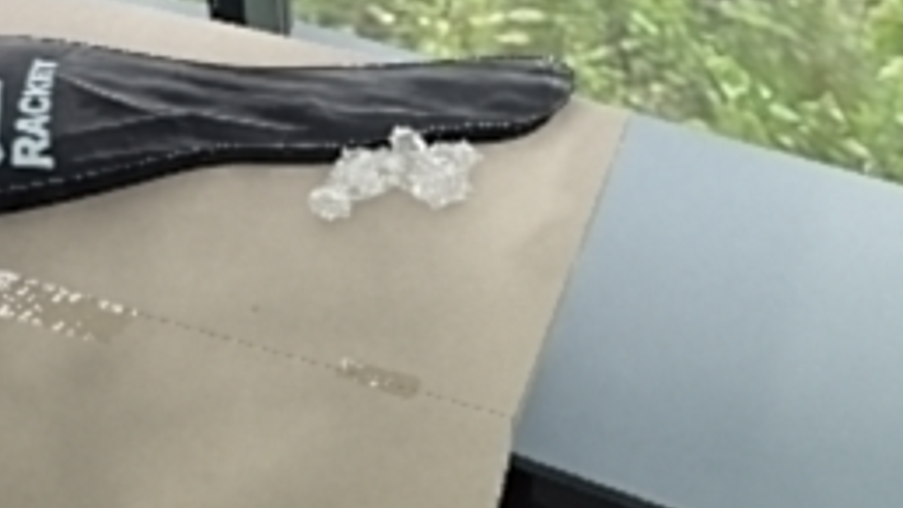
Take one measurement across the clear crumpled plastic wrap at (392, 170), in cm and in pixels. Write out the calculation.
True span ≈ 13.0 cm
Opposite edges: (333, 177), (475, 162)
Span in the image = √((475 − 333)² + (177 − 162)²) = 143 px
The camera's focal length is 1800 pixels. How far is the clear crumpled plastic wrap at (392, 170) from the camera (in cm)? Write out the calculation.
Distance = focal length × true span ÷ span in the image = 1800 × 13.0 ÷ 143 = 163.6 cm
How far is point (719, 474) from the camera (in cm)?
174.7
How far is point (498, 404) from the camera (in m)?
1.441
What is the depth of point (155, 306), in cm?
154.0
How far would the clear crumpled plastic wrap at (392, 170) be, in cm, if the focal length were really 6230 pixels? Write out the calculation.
Distance = focal length × true span ÷ span in the image = 6230 × 13.0 ÷ 143 = 566.4 cm
